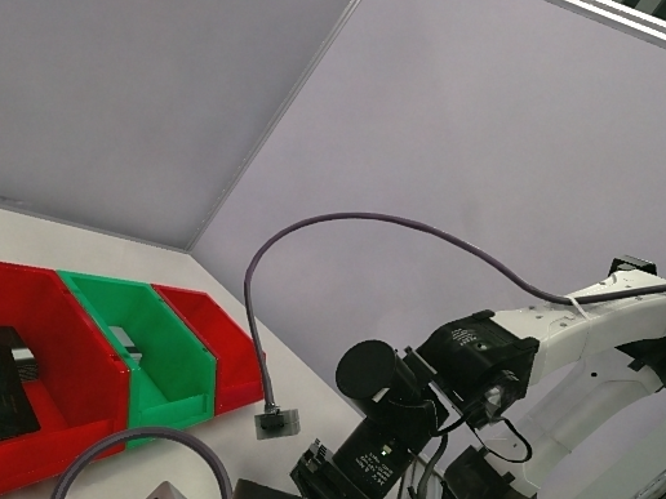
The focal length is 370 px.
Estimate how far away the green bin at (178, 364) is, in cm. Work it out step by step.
True size ≈ 18.5 cm
Edges: (118, 278), (186, 427)
Size in pixels = √((186 − 118)² + (427 − 278)²) = 164 px
Distance from the camera = focal length × true size ÷ size in pixels = 370 × 18.5 ÷ 164 = 41.7 cm
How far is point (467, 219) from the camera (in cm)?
79.2
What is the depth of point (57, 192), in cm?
65.6
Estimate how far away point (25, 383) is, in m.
0.327
